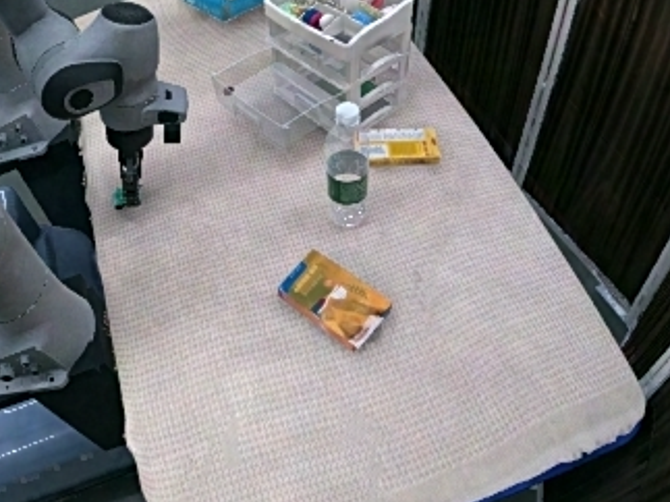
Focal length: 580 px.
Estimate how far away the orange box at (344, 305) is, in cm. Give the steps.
Real size ~ 14.9 cm
Edges: (294, 268), (375, 329)
Apparent size = sqrt((375 - 294)**2 + (329 - 268)**2) = 101 px
Depth = focal length * real size / apparent size = 580 * 14.9 / 101 = 85.6 cm
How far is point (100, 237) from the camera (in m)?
0.886
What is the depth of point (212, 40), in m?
1.143
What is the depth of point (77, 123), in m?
1.041
